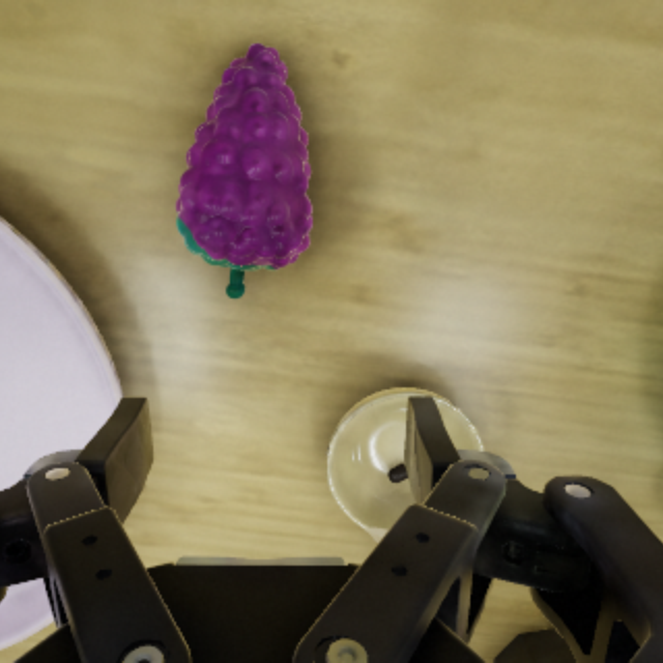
the purple toy fruit forward separation from fingertips along the tool axis: 1.2 inches
the surface at (469, 313) vs the surface at (104, 32) nearest fingers: the surface at (469, 313)
L/R of the purple toy fruit w.r.t. gripper: left
